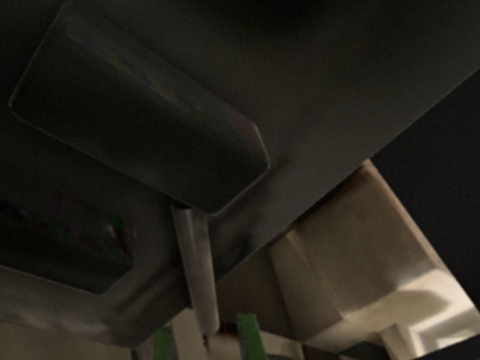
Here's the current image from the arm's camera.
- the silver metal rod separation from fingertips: 3.5 cm
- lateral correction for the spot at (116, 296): left
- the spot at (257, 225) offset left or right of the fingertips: right 2.6 cm
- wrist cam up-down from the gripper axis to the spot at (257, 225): up 4.3 cm
